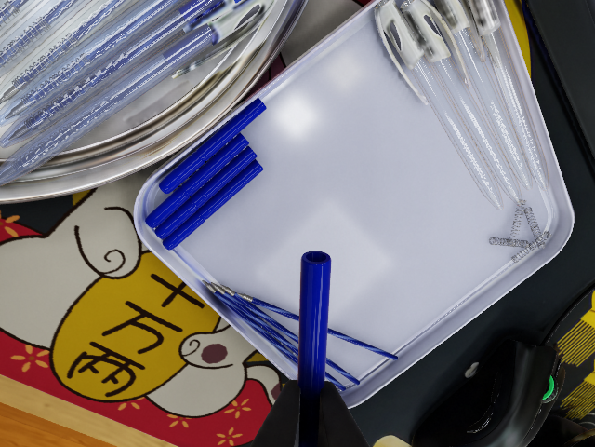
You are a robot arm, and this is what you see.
Estimate the true distance between the blue cylinder seen at [189, 206] and the black mouse seen at [501, 399]. Use cm. 23.3
At what distance from the camera does the empty pen barrel seen at [462, 30] appear (cm)? 18.7
how far apart the empty pen barrel seen at [462, 30] and the clear pen barrel seen at [391, 12]
Use cm. 3.5
